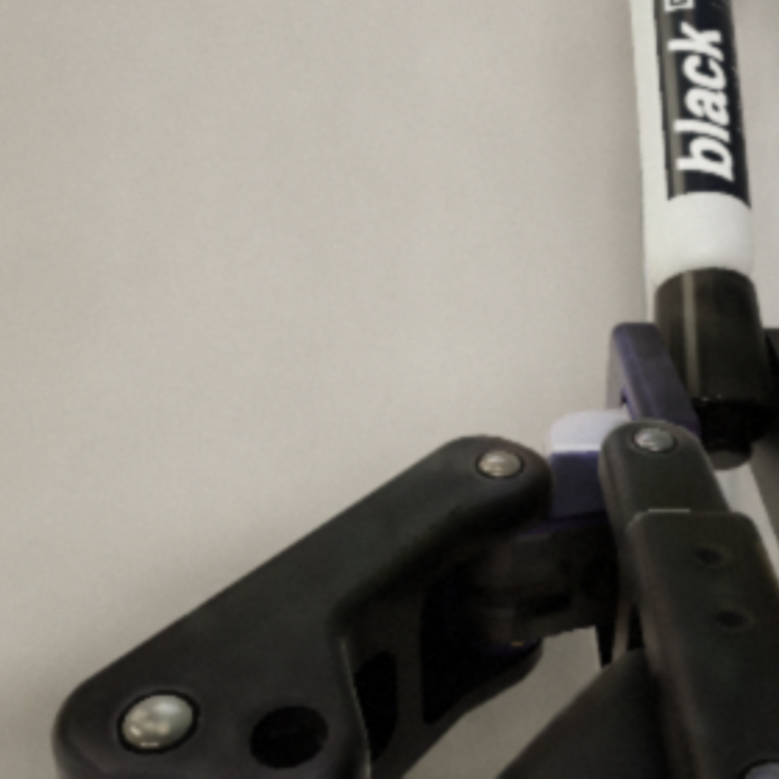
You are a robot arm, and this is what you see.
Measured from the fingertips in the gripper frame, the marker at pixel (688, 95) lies 1 millimeter left, 40 millimeters up and 23 millimeters forward.
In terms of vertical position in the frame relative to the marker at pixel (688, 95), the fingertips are further down.
